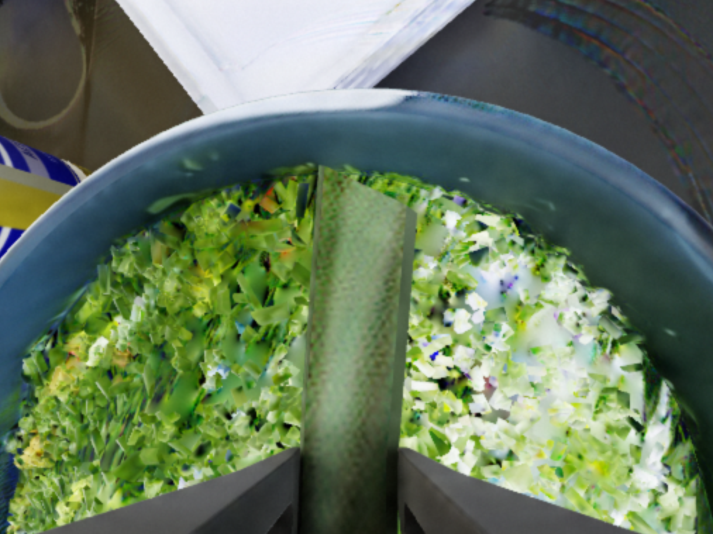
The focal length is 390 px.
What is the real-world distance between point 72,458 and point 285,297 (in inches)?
5.30

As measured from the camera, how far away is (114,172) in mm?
163

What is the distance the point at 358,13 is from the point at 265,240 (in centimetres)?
17.2

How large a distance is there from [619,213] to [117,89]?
376 millimetres

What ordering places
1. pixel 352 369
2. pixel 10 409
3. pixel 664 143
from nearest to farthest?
pixel 352 369 → pixel 10 409 → pixel 664 143

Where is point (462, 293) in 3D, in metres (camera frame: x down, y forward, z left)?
(0.012, 0.181, -0.049)

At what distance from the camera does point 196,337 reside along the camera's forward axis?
181 millimetres

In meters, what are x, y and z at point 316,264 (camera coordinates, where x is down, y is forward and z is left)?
(-0.001, 0.116, 0.012)

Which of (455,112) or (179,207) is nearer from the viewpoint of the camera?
(455,112)

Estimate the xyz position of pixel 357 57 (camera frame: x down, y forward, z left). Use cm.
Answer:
(-12.2, 22.6, 0.0)

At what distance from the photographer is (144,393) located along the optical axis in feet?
0.576

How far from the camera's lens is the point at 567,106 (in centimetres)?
27.4

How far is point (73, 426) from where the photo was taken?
0.635 ft

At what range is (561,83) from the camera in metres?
0.275

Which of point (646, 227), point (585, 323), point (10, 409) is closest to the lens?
point (646, 227)

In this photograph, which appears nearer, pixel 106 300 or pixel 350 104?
pixel 350 104

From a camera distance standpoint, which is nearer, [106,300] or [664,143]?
[106,300]

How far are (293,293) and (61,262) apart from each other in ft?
0.366

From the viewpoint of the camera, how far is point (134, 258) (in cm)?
19.5

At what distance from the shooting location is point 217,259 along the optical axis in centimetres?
19.0

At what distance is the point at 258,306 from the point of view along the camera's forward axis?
17.5 centimetres

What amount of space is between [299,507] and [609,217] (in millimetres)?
142

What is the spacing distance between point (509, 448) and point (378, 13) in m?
0.262
